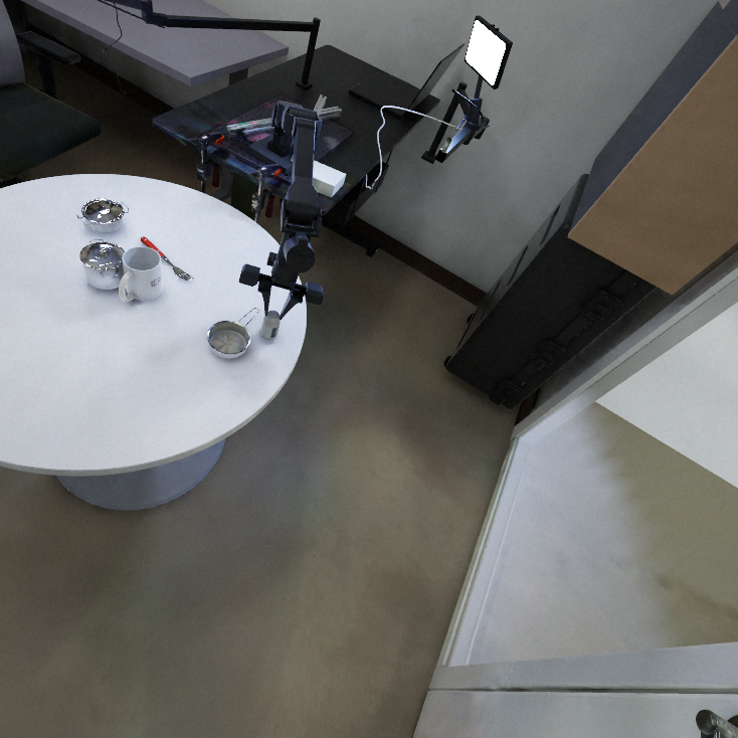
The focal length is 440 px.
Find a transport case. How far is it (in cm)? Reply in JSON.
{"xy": [549, 314], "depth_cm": 164.7}
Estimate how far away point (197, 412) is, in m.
0.916
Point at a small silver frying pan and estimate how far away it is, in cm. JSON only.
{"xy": [238, 336], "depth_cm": 105.9}
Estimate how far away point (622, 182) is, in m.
1.203
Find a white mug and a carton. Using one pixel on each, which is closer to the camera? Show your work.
White mug: at (147, 281), depth ~ 100.3 cm
Carton: at (679, 172), depth ~ 113.0 cm
Depths: 100.3 < 113.0
Closer to the camera: white mug
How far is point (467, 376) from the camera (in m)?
2.038
